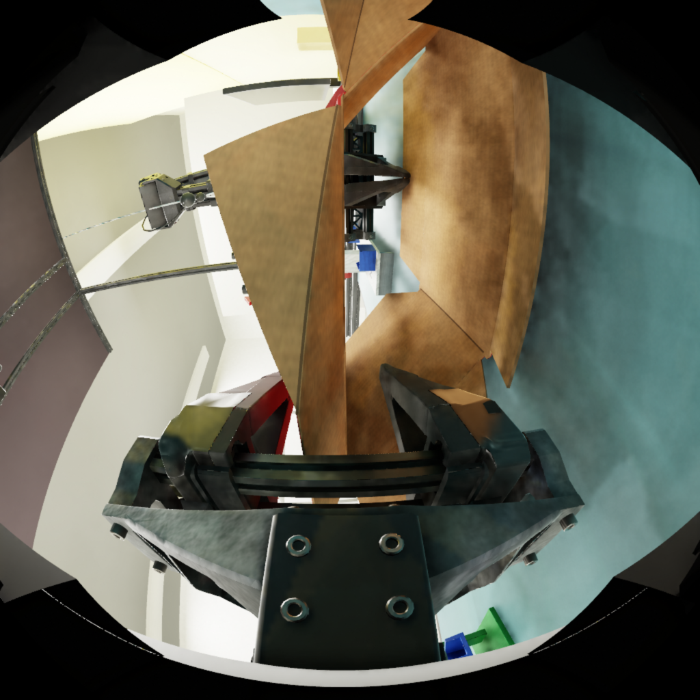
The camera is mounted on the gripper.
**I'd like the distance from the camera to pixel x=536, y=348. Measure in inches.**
4.7 inches

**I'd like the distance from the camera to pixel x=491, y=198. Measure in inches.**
5.3 inches

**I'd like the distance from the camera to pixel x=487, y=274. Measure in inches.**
6.0 inches

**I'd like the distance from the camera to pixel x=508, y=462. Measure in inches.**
2.9 inches

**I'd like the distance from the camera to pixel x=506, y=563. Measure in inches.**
2.3 inches

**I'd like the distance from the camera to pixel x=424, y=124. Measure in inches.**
7.9 inches

